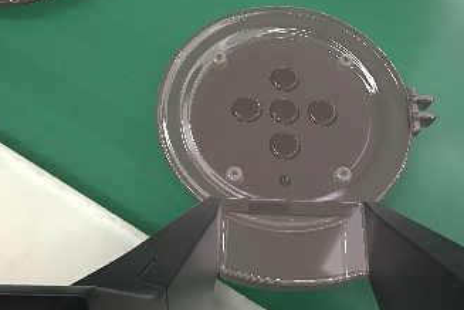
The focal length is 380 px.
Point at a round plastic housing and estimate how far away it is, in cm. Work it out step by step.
Position in the image: (314, 110)
Endpoints: (157, 94), (385, 195)
Apparent size = sqrt((385 - 157)**2 + (195 - 94)**2) = 249 px
Actual size ~ 8.5 cm
Depth = focal length * actual size / apparent size = 380 * 8.5 / 249 = 13.0 cm
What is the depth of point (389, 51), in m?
0.163
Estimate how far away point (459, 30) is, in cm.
17.0
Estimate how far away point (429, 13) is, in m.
0.173
